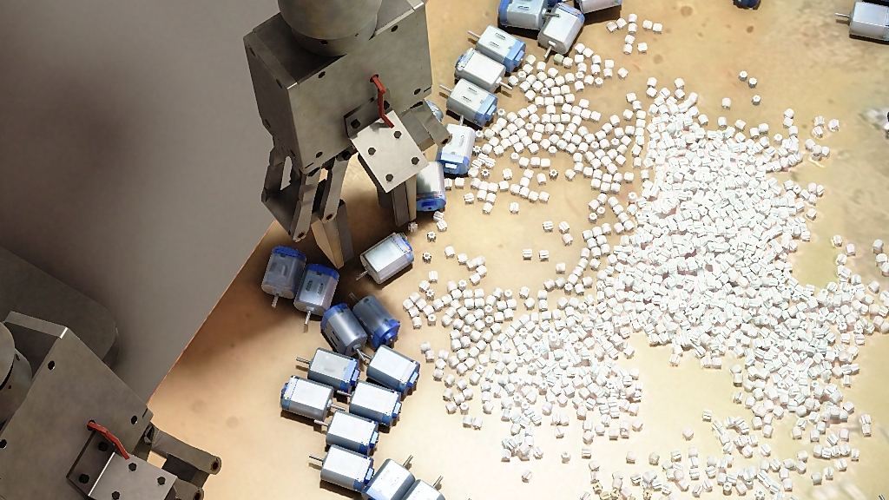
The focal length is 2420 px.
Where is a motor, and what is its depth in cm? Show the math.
Pixel: (387, 252)
Edge pixels: (355, 279), (408, 243)
Apparent size = √((408 - 355)² + (279 - 243)²) = 64 px
Real size ≈ 3.6 cm
Depth = focal length · real size / apparent size = 2420 · 3.6 / 64 = 136.1 cm
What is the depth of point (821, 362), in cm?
133.9
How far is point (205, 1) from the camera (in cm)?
227.9
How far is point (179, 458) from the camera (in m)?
1.239
